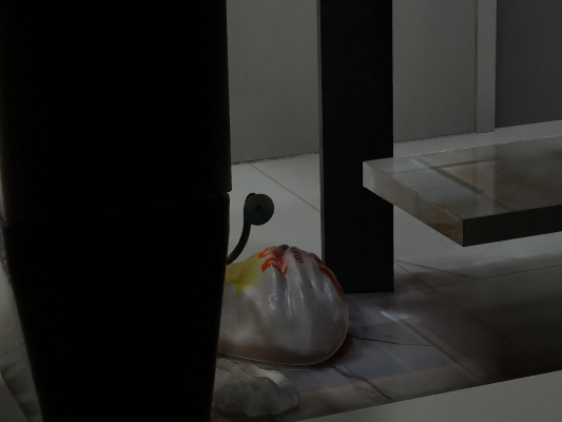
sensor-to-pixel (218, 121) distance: 2.53 meters
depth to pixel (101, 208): 2.49 meters
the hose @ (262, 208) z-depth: 2.58 meters
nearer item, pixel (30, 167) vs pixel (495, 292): pixel (30, 167)
